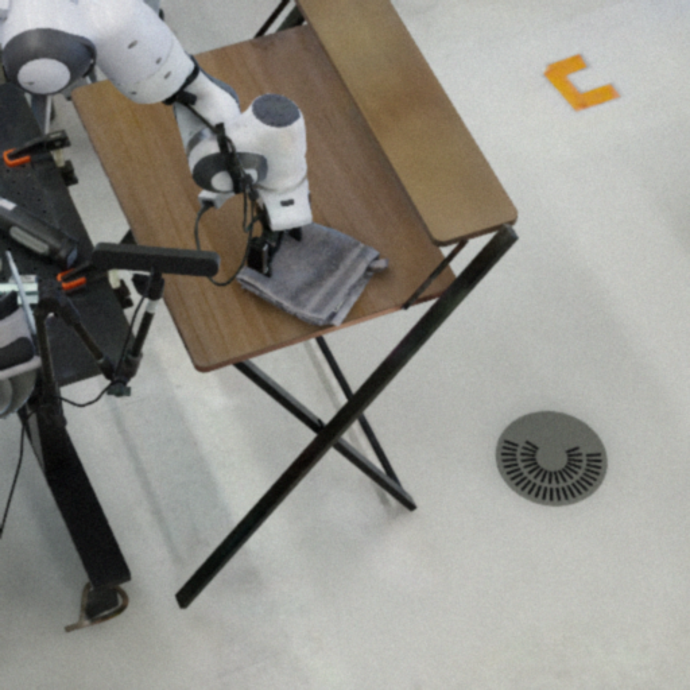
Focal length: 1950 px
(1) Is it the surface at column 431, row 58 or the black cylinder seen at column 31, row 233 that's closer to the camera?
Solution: black cylinder seen at column 31, row 233
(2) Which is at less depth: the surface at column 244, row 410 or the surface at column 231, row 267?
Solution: surface at column 231, row 267
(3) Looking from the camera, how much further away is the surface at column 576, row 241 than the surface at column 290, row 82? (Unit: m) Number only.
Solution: 0.72
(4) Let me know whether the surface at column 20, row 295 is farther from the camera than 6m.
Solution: No
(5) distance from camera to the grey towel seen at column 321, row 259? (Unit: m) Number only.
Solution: 3.12
